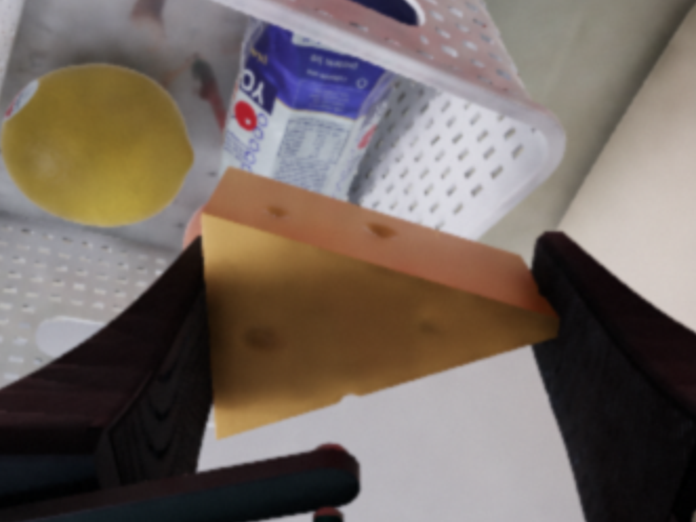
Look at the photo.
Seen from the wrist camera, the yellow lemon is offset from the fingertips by 75 mm left.
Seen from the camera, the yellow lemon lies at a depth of 223 mm.
